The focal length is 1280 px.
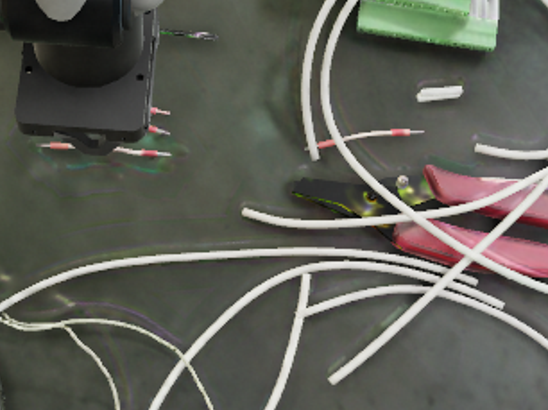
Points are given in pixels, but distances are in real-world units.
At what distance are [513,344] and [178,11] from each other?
0.295 meters

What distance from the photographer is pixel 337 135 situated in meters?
0.768

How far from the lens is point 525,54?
82.8cm

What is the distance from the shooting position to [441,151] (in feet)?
2.607

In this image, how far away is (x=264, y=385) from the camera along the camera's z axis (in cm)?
72.4

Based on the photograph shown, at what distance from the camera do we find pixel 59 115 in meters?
0.640

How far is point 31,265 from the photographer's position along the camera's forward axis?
2.439 feet

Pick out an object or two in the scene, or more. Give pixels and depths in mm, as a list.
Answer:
- red handled wire stripper (405, 187): 776 mm

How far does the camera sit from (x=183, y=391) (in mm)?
719

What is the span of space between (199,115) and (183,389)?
176 millimetres

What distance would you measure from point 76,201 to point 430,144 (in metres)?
0.220

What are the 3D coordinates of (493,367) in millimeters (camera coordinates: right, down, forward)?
(125, 93, 739)

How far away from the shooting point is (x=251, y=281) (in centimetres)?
75.0

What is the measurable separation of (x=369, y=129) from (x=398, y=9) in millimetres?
81

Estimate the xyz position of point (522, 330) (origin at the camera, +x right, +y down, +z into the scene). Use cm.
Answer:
(14.3, 7.2, 74.6)
